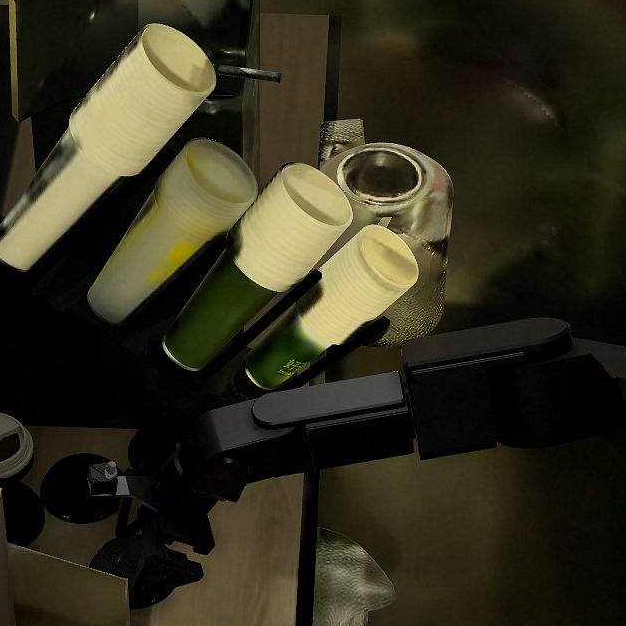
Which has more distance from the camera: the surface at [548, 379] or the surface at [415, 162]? surface at [415, 162]
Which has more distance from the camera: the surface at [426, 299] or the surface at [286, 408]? surface at [426, 299]
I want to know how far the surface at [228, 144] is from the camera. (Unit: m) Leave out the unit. 2.48
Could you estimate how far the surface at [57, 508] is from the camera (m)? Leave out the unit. 2.51
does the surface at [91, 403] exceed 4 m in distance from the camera no
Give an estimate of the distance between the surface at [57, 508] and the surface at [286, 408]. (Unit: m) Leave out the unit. 0.33
